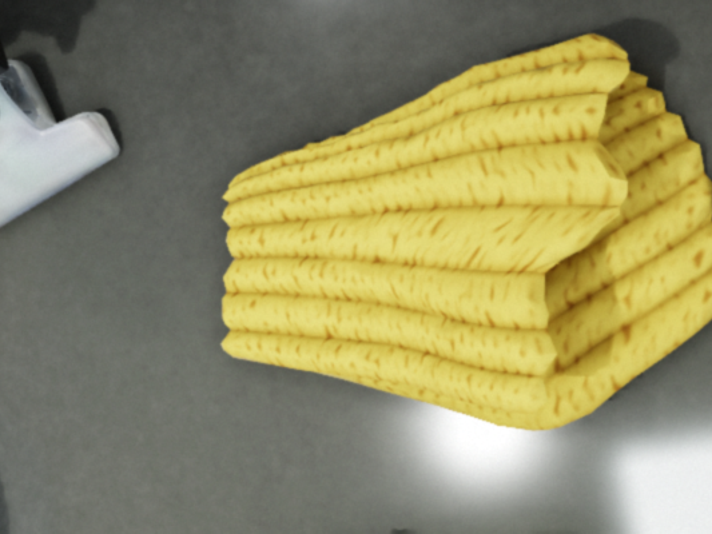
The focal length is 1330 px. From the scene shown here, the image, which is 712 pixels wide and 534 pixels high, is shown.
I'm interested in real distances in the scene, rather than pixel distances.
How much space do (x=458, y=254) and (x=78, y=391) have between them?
23.4 centimetres

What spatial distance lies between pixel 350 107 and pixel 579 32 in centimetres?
10.8

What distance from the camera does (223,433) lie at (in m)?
0.64

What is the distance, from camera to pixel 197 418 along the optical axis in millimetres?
642

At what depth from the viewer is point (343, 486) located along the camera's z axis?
61.7cm

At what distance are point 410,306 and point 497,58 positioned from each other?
0.384 ft

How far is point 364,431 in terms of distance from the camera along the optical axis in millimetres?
611

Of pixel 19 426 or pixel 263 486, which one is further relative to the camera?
pixel 19 426

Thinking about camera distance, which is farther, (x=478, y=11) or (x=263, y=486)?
(x=263, y=486)

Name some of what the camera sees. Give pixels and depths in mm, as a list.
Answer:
- yellow ribbed cloth [489,226]: 524 mm
- white clip [0,135]: 638 mm

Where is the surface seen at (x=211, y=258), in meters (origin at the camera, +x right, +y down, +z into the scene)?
(-0.069, -0.004, 0.634)

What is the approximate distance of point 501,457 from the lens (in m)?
0.59

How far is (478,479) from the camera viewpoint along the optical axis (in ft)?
1.95

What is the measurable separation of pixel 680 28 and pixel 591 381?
0.15 meters

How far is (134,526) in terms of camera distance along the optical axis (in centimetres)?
65.9

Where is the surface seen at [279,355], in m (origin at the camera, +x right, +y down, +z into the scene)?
(-0.034, 0.039, 0.587)

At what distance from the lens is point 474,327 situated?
0.52 meters
